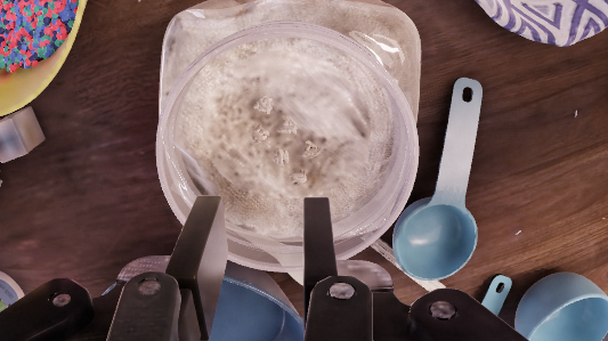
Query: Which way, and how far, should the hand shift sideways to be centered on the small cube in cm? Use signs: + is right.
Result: -19.3
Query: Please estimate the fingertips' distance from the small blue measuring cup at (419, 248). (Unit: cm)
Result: 22.9
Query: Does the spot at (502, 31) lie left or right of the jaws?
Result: right
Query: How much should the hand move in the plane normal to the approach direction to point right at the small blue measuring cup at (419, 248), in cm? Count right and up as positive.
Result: [9.9, -12.7]
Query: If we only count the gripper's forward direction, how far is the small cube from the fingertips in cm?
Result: 14.5
